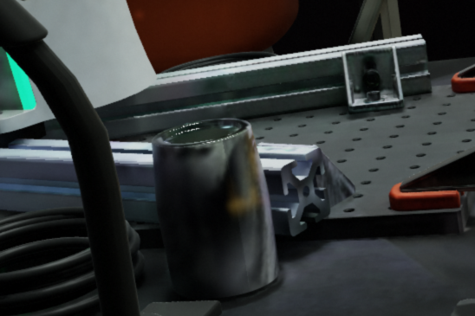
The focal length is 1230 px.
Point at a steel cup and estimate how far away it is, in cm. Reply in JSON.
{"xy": [211, 246], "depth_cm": 62.6}
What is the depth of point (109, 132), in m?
0.965
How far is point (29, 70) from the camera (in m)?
0.516
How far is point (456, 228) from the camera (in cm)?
66.6
